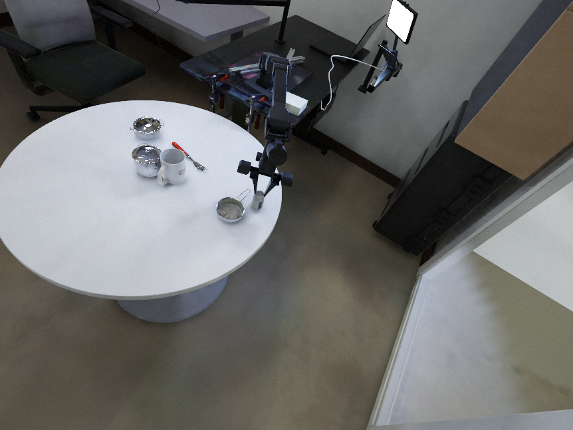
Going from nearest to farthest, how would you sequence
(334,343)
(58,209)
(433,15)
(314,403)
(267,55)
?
(58,209), (267,55), (314,403), (334,343), (433,15)

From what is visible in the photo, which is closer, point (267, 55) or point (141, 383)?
point (267, 55)

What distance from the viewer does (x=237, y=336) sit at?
1.50 m

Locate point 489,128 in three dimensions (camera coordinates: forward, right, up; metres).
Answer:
(1.234, 0.874, 0.371)

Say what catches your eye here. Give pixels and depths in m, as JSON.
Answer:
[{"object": "small silver frying pan", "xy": [236, 207], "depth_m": 1.064}, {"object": "white mug", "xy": [176, 171], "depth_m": 1.016}, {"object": "carton", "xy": [528, 99], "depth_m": 1.109}, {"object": "laptop computer", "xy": [333, 43], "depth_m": 1.869}, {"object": "transport case", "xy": [442, 193], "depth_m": 1.624}]

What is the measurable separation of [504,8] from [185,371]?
2.44 m

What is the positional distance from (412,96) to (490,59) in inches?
18.54

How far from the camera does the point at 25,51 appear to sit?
140.1 centimetres

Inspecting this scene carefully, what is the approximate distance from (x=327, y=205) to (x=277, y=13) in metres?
1.46

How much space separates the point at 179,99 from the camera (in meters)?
2.55

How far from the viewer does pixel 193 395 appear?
1308 millimetres

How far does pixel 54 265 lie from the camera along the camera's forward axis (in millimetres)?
807

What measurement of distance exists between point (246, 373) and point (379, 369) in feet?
2.35

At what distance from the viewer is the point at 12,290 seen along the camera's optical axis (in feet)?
4.59

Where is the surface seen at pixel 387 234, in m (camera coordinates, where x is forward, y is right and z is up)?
(2.017, 0.710, -0.135)

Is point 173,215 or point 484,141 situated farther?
point 484,141

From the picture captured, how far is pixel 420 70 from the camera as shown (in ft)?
6.25

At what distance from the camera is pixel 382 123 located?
2.25 metres
